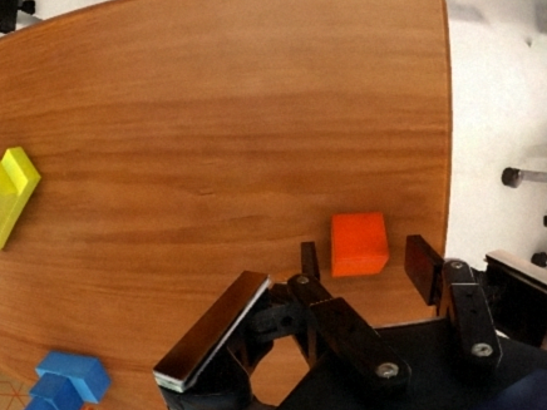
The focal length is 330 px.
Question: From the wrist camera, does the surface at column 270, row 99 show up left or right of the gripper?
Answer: left

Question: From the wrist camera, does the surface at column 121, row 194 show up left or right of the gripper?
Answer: left

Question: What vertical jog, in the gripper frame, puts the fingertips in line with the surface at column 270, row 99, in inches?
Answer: up: 3.1 inches

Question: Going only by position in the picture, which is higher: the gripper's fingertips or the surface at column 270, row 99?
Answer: the surface at column 270, row 99

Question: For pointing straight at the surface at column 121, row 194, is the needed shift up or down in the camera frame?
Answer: up

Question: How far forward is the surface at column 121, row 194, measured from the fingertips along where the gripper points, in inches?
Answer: 0.8 inches

